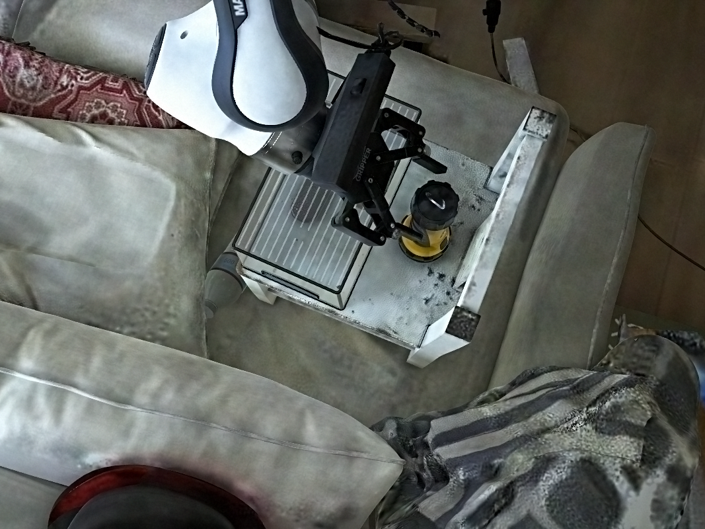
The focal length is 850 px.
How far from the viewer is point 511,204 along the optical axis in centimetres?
89.2

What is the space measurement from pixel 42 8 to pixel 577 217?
0.962 m

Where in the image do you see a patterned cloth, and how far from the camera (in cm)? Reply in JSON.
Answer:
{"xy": [499, 438], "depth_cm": 104.5}

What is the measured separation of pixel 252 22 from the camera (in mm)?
683

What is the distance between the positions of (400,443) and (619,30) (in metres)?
1.239

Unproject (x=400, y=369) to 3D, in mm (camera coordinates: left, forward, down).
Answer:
(-79, 1392, 172)

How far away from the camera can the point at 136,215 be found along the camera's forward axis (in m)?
1.238

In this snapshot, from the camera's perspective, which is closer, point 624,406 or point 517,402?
point 624,406

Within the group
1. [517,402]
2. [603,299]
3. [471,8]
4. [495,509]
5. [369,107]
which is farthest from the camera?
[471,8]

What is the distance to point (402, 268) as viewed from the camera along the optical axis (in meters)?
1.121

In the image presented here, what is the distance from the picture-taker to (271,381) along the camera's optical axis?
3.587 feet

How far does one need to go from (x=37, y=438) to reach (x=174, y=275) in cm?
33.9

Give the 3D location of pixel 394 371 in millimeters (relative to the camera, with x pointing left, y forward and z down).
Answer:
(-68, 1390, 174)

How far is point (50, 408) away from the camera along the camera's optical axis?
980 millimetres

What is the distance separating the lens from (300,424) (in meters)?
1.007

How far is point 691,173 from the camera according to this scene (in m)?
1.852

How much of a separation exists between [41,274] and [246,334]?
0.344 meters

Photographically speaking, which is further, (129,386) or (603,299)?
(603,299)
